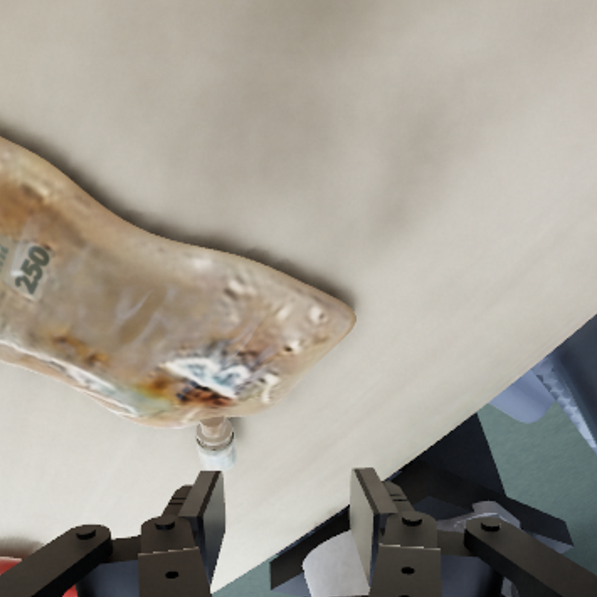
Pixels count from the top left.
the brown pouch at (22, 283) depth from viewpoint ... 155 millimetres.
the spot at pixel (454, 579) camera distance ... 91 millimetres.
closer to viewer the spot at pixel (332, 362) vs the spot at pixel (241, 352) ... The spot at pixel (241, 352).
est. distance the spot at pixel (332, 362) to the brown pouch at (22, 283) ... 136 millimetres.
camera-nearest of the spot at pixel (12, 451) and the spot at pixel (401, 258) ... The spot at pixel (401, 258).
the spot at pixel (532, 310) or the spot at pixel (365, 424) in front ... The spot at pixel (532, 310).
